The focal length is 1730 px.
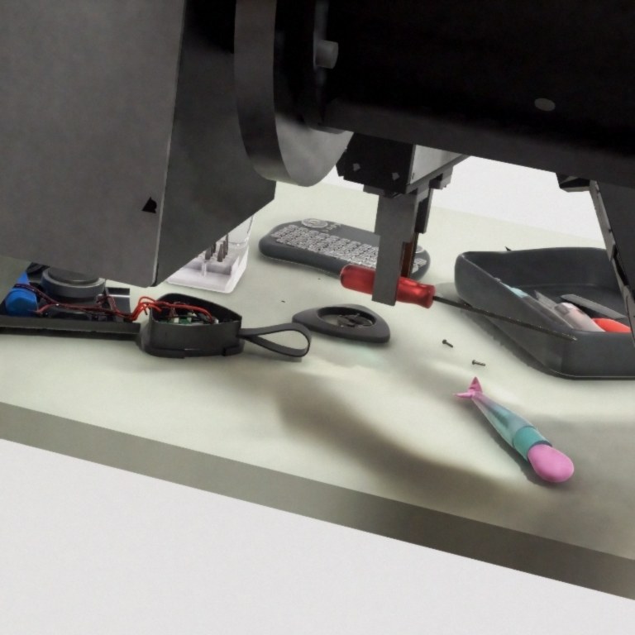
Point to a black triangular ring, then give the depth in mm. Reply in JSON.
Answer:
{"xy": [311, 318], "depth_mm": 1294}

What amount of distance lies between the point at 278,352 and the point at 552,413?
19.6 cm

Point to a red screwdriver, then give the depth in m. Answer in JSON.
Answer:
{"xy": [417, 293], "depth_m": 1.178}

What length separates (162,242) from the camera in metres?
0.680

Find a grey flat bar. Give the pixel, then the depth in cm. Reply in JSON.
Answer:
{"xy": [610, 313], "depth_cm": 136.7}

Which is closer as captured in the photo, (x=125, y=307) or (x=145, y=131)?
(x=145, y=131)

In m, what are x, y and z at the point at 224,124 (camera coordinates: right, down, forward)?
(-0.039, -0.081, 0.724)

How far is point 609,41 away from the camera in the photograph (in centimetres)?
62.6

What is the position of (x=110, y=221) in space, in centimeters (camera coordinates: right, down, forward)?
(-8.1, -3.8, 67.6)

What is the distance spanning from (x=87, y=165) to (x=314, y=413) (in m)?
0.492

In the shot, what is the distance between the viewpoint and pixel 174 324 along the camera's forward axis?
1.193 m

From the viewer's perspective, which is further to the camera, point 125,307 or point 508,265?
point 508,265

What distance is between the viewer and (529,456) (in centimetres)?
109.4

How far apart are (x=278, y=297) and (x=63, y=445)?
311mm

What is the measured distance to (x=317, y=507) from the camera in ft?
3.440

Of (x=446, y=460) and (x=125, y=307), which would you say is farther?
(x=125, y=307)

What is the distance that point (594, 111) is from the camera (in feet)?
2.131

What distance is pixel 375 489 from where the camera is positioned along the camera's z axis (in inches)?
41.09

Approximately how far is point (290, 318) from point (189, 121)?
63.5 centimetres

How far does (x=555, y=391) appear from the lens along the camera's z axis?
1241mm
